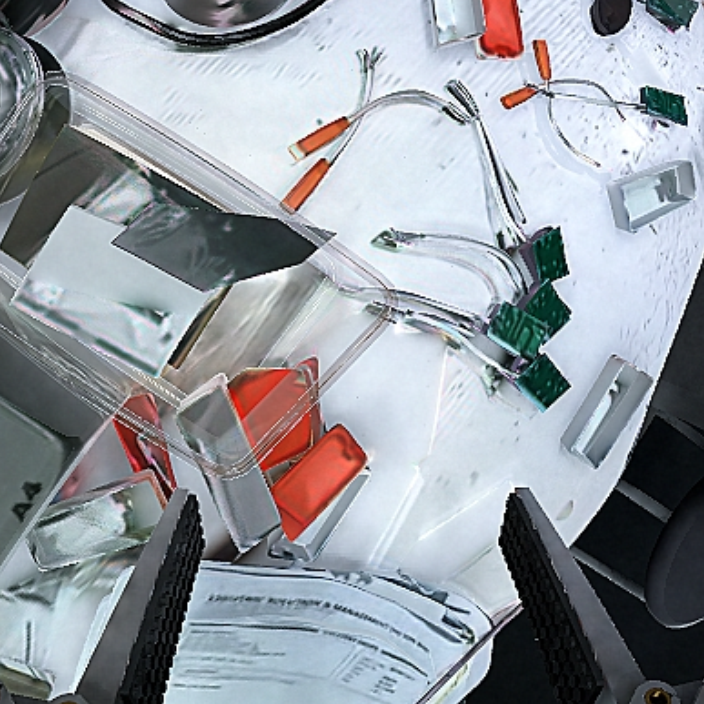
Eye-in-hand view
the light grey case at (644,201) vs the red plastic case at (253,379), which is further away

The light grey case is further away.

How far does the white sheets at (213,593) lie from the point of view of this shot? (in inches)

Roughly 10.6 inches.

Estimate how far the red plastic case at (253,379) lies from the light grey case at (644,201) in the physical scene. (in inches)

My estimate is 10.6 inches.

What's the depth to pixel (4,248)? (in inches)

That's 8.1 inches.

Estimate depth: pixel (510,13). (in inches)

Roughly 10.5 inches.

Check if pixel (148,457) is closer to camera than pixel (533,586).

No.

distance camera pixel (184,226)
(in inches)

I'd say 8.3 inches.

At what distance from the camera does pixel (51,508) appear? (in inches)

Somewhere near 10.2 inches.

